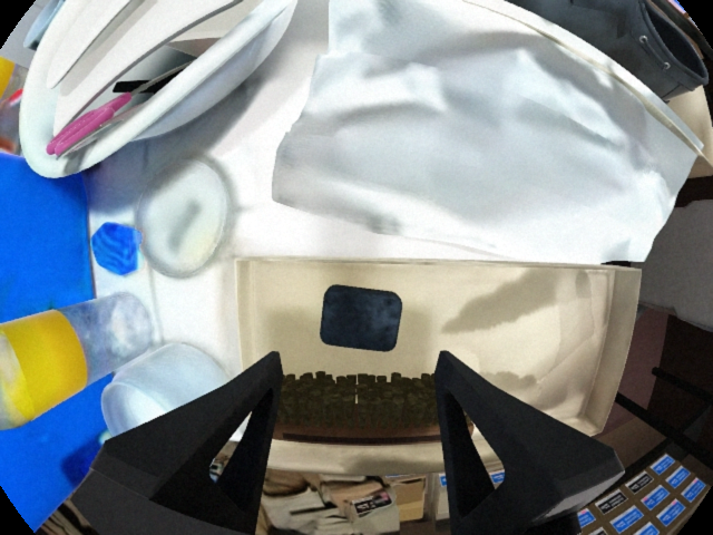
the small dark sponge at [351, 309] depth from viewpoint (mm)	172
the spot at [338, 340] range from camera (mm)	174
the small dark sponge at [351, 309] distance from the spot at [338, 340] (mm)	22
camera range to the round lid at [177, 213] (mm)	194
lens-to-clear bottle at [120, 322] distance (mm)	163
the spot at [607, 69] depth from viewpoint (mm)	84
